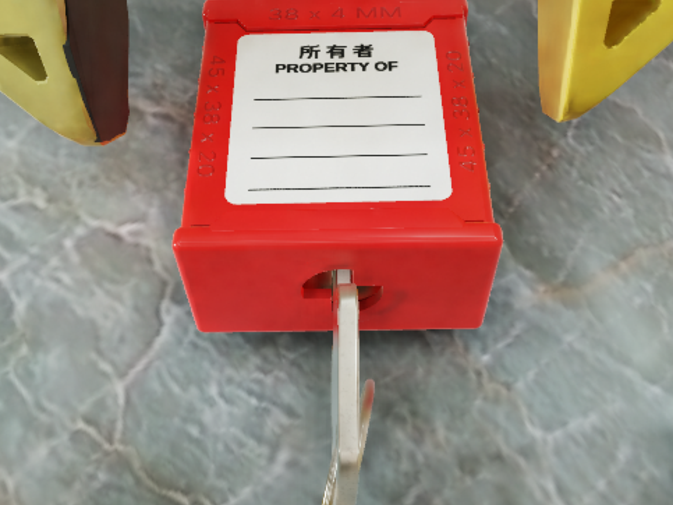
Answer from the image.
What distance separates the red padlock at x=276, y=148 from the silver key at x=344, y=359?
31 millimeters.
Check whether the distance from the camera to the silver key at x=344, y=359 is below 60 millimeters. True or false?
False.
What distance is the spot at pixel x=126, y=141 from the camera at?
132 millimeters.
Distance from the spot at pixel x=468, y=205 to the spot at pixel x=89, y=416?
60 millimeters.
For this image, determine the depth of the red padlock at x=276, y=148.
102 millimeters.
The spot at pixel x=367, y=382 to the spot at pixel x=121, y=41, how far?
56 millimeters.
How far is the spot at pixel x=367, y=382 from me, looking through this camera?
96 millimeters.
